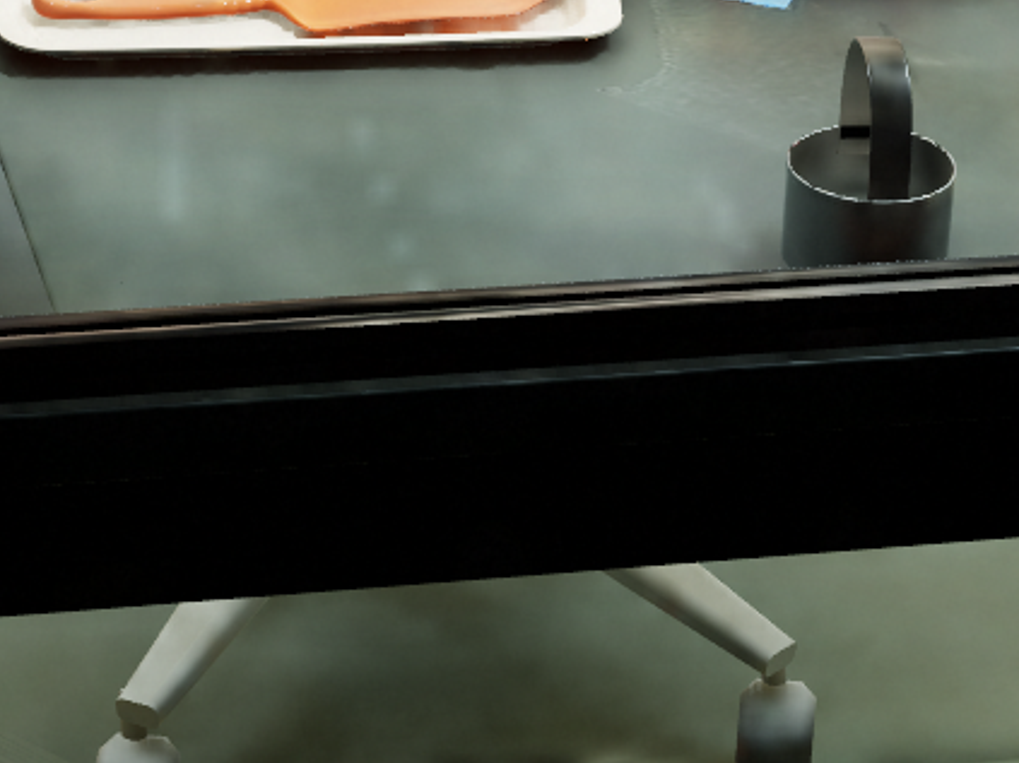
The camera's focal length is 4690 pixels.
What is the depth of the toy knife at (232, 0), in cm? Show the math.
Physical size ≈ 17.8 cm
Edge pixels: (31, 0), (539, 2)
Size in the image = √((539 − 31)² + (2 − 0)²) = 508 px
Depth = focal length × physical size ÷ size in the image = 4690 × 17.8 ÷ 508 = 164.3 cm
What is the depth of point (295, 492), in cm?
148.1
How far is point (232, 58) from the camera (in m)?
1.636
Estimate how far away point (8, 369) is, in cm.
141.7
